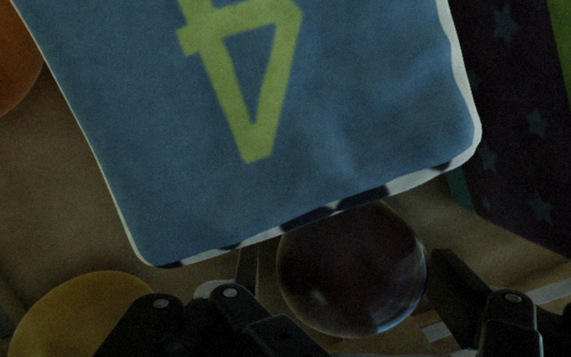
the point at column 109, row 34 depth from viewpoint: 81 millimetres
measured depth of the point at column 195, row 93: 84 millimetres
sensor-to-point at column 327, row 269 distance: 129 millimetres
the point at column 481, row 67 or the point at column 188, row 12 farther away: the point at column 481, row 67
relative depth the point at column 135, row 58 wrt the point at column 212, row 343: -29 millimetres
